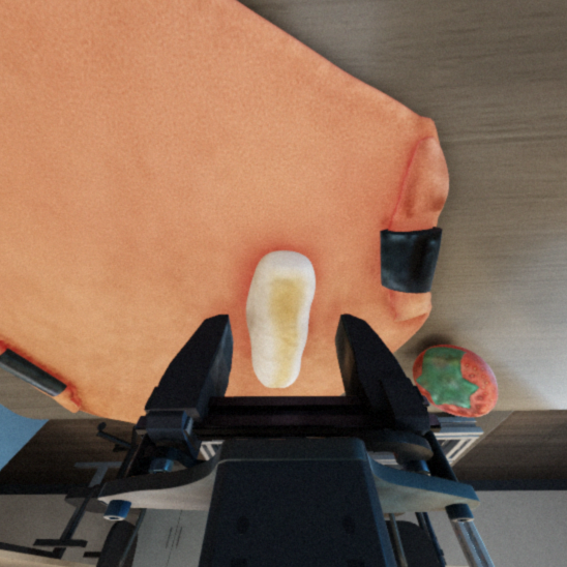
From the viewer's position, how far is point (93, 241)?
0.105 m

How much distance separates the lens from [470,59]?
0.240ft

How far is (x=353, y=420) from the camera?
73mm

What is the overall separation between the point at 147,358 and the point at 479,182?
0.214 metres

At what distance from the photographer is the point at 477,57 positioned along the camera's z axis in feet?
0.239

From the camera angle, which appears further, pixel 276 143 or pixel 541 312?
pixel 541 312

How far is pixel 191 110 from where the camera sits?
0.077 m

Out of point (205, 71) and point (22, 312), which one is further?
point (22, 312)

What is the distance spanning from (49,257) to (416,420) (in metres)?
0.173

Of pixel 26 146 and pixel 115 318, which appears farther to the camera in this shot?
pixel 115 318

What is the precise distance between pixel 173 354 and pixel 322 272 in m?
0.119

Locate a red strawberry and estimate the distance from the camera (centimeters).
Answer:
(465, 388), 12.3 centimeters

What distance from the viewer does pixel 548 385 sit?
182 mm

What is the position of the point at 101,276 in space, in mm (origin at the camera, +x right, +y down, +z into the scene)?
(-97, -4, 117)

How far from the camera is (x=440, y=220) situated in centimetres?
10.4

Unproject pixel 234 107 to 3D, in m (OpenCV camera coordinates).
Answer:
(-0.017, -0.062, 0.077)

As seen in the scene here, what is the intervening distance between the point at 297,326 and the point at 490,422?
1.328 feet

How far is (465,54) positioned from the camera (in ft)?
0.238

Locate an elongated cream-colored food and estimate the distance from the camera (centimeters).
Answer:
[282,301], 10.0 centimeters
